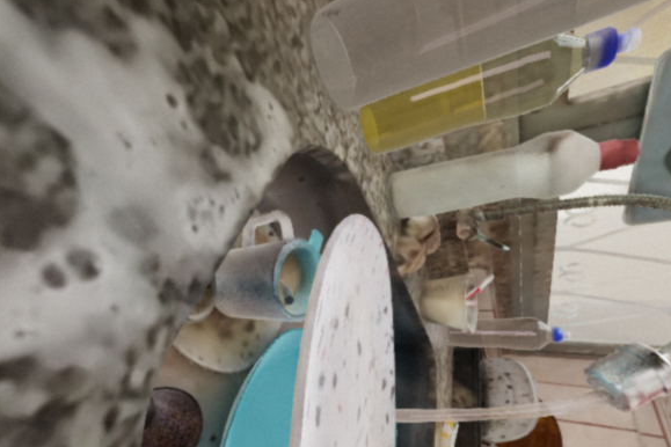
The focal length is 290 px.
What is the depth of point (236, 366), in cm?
32.1
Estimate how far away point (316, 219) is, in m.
0.372
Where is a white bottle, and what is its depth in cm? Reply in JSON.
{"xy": [555, 174], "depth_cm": 30.2}
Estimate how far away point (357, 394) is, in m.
0.147
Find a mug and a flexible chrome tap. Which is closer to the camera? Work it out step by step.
Mug: pixel (250, 299), depth ≈ 27.4 cm
Flexible chrome tap: pixel (643, 382), depth ≈ 22.9 cm
Compare the depths: 22.9 < 27.4
Closer: flexible chrome tap
